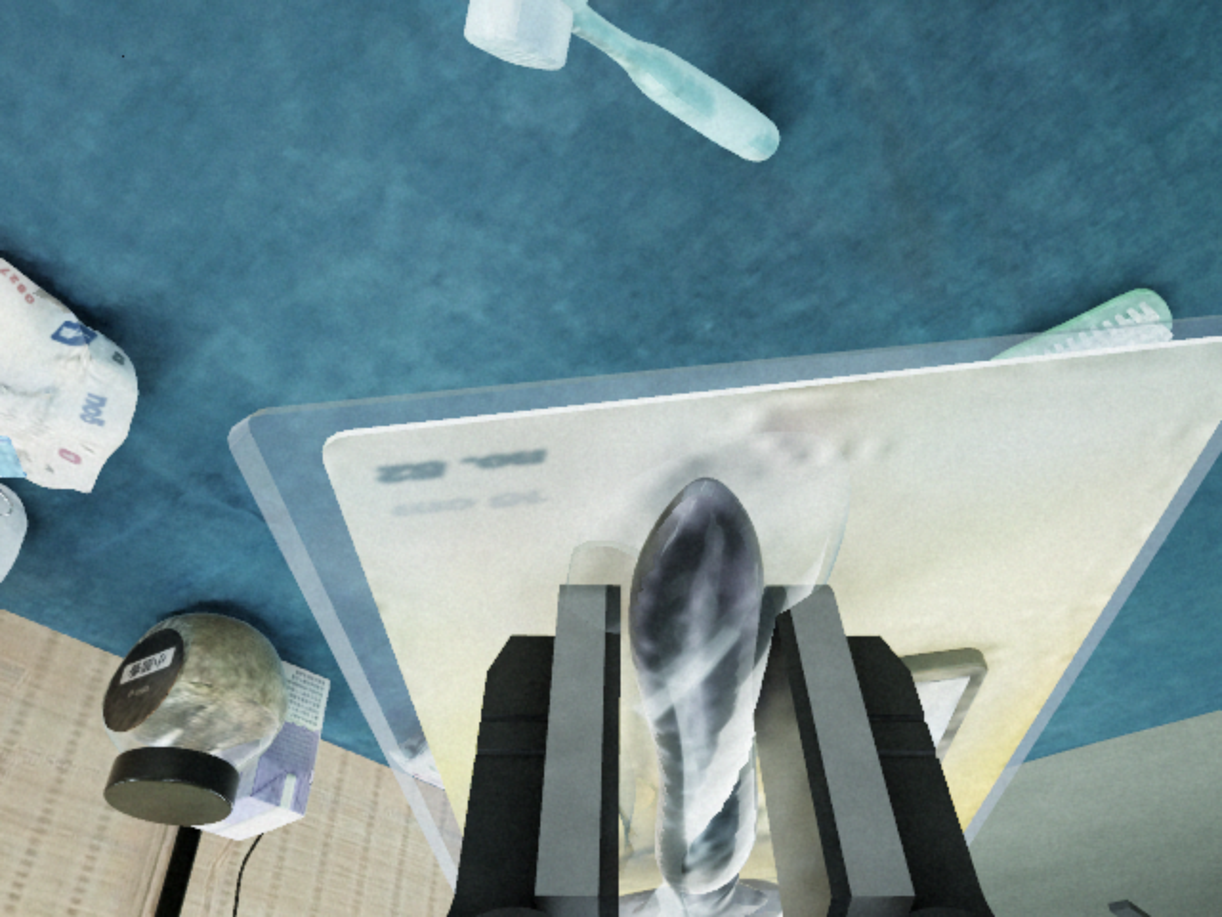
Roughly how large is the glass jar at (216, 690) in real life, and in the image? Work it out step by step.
Actual size ≈ 9.6 cm
Edges: (115, 674), (287, 702)
Size in pixels = √((287 − 115)² + (702 − 674)²) = 174 px
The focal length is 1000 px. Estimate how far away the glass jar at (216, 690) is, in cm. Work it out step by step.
Distance = focal length × actual size ÷ size in pixels = 1000 × 9.6 ÷ 174 = 55.2 cm
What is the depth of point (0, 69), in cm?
32.0
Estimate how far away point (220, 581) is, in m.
0.55
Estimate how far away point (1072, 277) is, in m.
0.39
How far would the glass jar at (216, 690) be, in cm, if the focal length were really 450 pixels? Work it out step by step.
Distance = focal length × actual size ÷ size in pixels = 450 × 9.6 ÷ 174 = 24.8 cm
